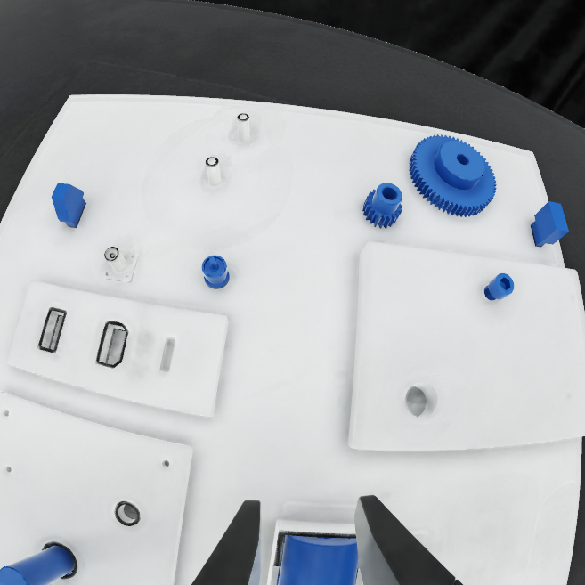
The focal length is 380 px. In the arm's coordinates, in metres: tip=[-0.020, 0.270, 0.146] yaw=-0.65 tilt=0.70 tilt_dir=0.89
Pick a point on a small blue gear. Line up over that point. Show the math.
Small blue gear: at (382, 207)
Where the gripper would land: (286, 474)
Gap right in the picture: about 0.054 m
Gap up in the picture: about 0.136 m
Picture right, in the arm's axes = (cos(yaw), sin(yaw)) = (cos(-0.65), sin(-0.65)) = (0.796, -0.605)
Picture up, in the arm's axes = (-sin(yaw), cos(yaw)) = (0.605, 0.796)
Move = gap right * picture right + gap up * picture up = 0.054 * (0.796, -0.605) + 0.136 * (0.605, 0.796) = (0.125, 0.076) m
Goal = tip + move = (-0.020, 0.270) + (0.125, 0.076) = (0.105, 0.346) m
Length of the move = sqrt(0.125^2 + 0.076^2) = 0.146 m
Lined up before the move (within 0.02 m)? 0.146 >= 0.02, so no
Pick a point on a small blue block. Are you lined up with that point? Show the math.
Small blue block: at (64, 200)
Where the gripper would land: (286, 474)
Gap right in the picture: about -0.125 m
Gap up in the picture: about 0.133 m
Picture right, in the arm's axes = (cos(yaw), sin(yaw)) = (cos(-0.65), sin(-0.65)) = (0.796, -0.605)
Picture up, in the arm's axes = (-sin(yaw), cos(yaw)) = (0.605, 0.796)
Move = gap right * picture right + gap up * picture up = -0.125 * (0.796, -0.605) + 0.133 * (0.605, 0.796) = (-0.019, 0.181) m
Goal = tip + move = (-0.020, 0.270) + (-0.019, 0.181) = (-0.039, 0.451) m
Length of the move = sqrt((-0.019)^2 + 0.181^2) = 0.182 m
Lined up (within 0.02 m)? 0.182 >= 0.02, so no
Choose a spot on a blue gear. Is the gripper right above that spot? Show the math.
Blue gear: at (455, 172)
Where the gripper would land: (286, 474)
Gap right in the picture: about 0.105 m
Gap up in the picture: about 0.163 m
Picture right, in the arm's axes = (cos(yaw), sin(yaw)) = (cos(-0.65), sin(-0.65)) = (0.796, -0.605)
Picture up, in the arm's axes = (-sin(yaw), cos(yaw)) = (0.605, 0.796)
Move = gap right * picture right + gap up * picture up = 0.105 * (0.796, -0.605) + 0.163 * (0.605, 0.796) = (0.182, 0.066) m
Goal = tip + move = (-0.020, 0.270) + (0.182, 0.066) = (0.162, 0.336) m
Length of the move = sqrt(0.182^2 + 0.066^2) = 0.194 m
Lined up (within 0.02 m)? 0.194 >= 0.02, so no
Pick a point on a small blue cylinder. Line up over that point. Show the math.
Small blue cylinder: at (218, 277)
Where the gripper would land: (286, 474)
Gap right in the picture: about -0.034 m
Gap up in the picture: about 0.095 m
Picture right, in the arm's axes = (cos(yaw), sin(yaw)) = (cos(-0.65), sin(-0.65)) = (0.796, -0.605)
Picture up, in the arm's axes = (-sin(yaw), cos(yaw)) = (0.605, 0.796)
Move = gap right * picture right + gap up * picture up = -0.034 * (0.796, -0.605) + 0.095 * (0.605, 0.796) = (0.030, 0.096) m
Goal = tip + move = (-0.020, 0.270) + (0.030, 0.096) = (0.010, 0.366) m
Length of the move = sqrt(0.030^2 + 0.096^2) = 0.101 m
Lined up before the move (within 0.02 m)? 0.101 >= 0.02, so no
